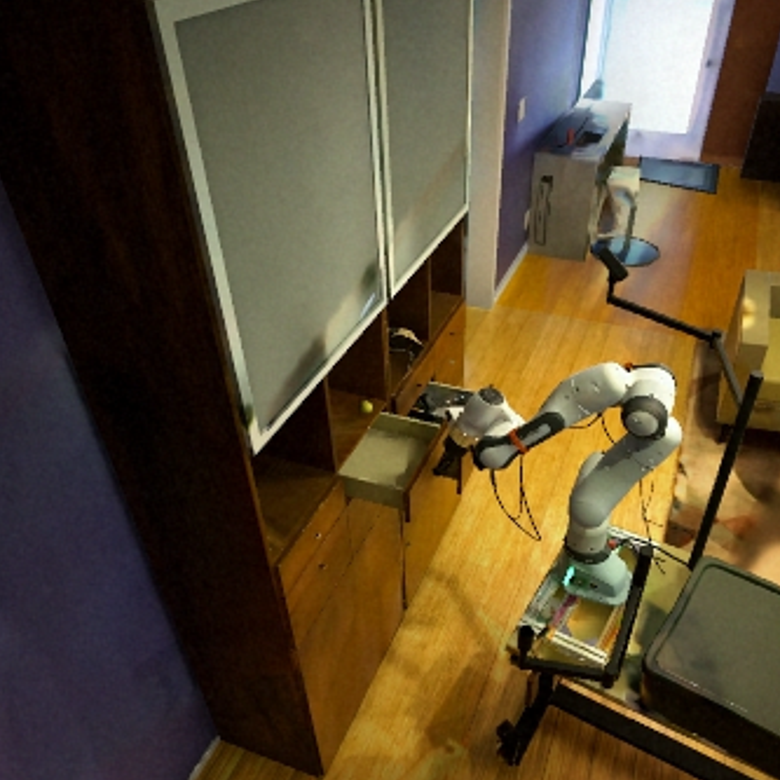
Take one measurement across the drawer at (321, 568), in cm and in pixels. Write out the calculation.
True span ≈ 35.8 cm
Edge pixels: (286, 628), (349, 523)
Apparent span = √((349 − 286)² + (628 − 523)²) = 122 px
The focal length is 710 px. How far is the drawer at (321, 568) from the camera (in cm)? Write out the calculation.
Distance from the camera = focal length × true span / apparent span = 710 × 35.8 / 122 = 208.3 cm
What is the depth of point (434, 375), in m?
2.590
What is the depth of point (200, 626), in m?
2.027
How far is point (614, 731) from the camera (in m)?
2.407
